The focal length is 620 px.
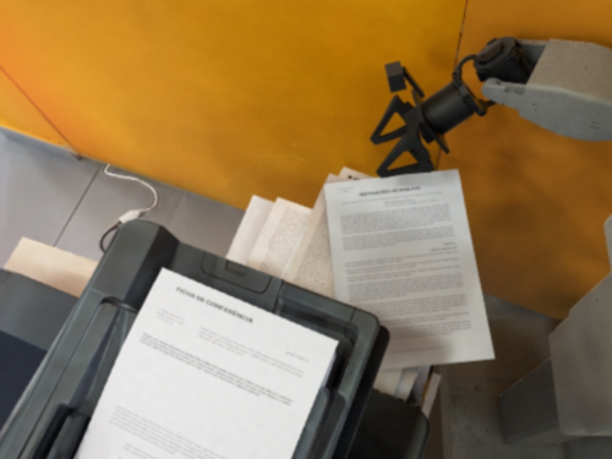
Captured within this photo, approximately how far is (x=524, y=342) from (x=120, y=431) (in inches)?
47.93

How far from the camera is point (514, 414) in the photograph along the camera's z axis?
137.8 cm

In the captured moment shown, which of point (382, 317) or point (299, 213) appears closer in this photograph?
point (382, 317)

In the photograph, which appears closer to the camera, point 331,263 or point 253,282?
point 253,282

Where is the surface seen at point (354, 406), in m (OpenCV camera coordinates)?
(0.054, 0.197, 0.688)

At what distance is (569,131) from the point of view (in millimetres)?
825

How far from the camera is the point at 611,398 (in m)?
0.772

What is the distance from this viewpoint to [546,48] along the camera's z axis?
32.20 inches

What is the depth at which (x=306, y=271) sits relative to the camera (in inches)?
36.75

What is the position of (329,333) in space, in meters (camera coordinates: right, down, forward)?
(0.027, 0.116, 0.693)

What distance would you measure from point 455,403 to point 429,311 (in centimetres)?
76.2

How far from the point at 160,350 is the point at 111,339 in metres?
0.061

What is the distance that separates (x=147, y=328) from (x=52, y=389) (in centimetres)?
11.2

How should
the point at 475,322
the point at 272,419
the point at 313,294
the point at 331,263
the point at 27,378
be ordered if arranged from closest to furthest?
the point at 272,419 < the point at 313,294 < the point at 27,378 < the point at 475,322 < the point at 331,263

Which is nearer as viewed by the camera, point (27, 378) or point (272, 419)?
point (272, 419)

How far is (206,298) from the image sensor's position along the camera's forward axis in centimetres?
65.4

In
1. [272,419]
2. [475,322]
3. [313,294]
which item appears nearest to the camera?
[272,419]

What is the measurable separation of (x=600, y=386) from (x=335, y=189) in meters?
0.461

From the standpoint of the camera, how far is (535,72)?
2.630ft

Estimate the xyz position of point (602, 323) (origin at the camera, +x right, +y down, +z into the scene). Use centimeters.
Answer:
(38.3, 12.2, 79.8)

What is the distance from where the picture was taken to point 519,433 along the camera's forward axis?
4.388ft

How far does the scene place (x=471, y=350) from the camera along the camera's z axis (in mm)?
860

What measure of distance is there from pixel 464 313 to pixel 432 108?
295 mm
